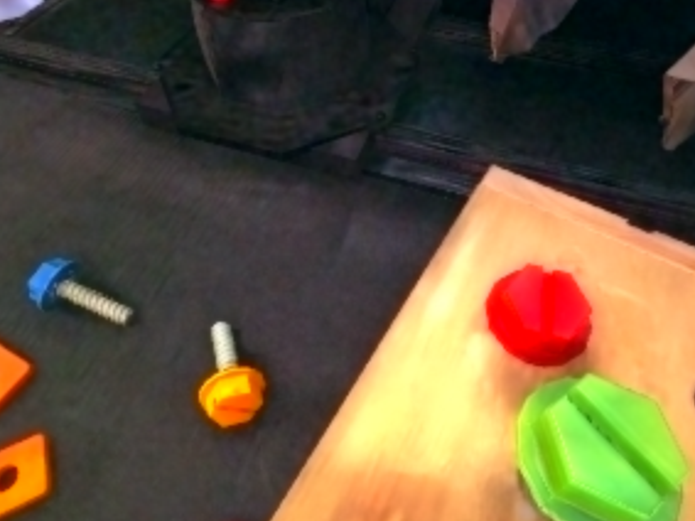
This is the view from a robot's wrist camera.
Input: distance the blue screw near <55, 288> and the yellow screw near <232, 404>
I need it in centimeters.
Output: 13.5 cm.
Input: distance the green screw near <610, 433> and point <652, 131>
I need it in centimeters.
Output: 37.3 cm.
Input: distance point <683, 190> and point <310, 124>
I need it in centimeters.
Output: 26.6 cm.
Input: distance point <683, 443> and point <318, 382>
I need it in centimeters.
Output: 18.3 cm.
